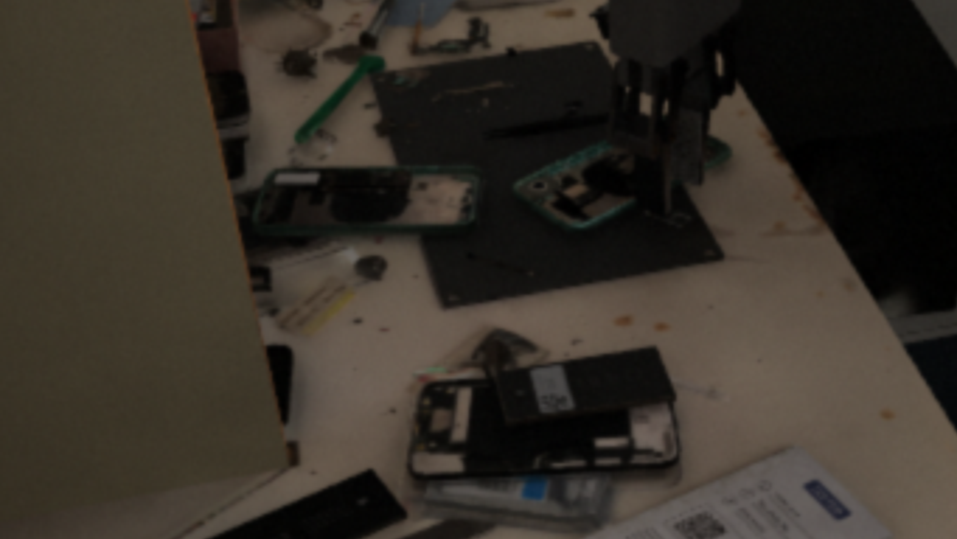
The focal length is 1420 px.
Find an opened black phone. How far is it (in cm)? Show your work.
Pixel: (444, 439)
Edges: (409, 431), (676, 418)
Apparent span = sqrt((676 - 409)^2 + (431 - 418)^2) = 267 px
Physical span: about 15.1 cm
Distance = focal length * physical span / apparent span = 1420 * 15.1 / 267 = 80.3 cm
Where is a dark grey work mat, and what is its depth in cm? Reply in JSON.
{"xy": [464, 136], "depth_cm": 104.7}
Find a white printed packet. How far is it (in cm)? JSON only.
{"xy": [784, 517], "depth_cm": 75.0}
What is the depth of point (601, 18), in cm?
87.8
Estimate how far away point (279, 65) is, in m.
1.14
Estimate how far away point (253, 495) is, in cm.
78.4
